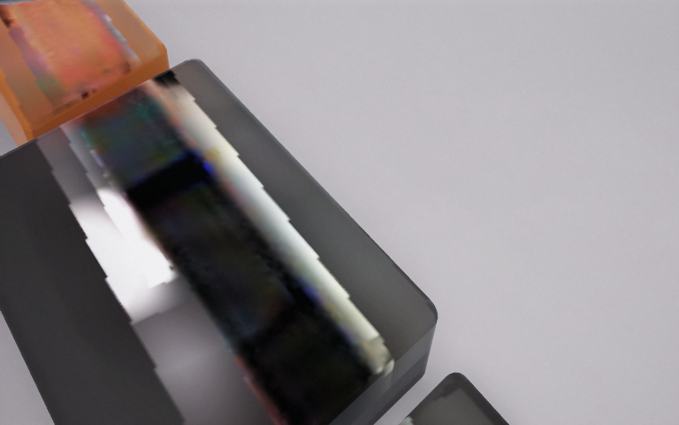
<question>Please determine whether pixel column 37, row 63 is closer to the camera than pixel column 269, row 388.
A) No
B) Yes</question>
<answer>A</answer>
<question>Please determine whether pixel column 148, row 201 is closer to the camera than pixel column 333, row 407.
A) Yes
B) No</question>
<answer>B</answer>
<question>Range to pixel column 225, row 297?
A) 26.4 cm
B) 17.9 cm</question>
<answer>B</answer>
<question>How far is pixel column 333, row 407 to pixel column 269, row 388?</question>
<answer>1.5 cm.</answer>
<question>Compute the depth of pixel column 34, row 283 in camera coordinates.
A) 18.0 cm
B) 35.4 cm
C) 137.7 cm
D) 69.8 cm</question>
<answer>A</answer>
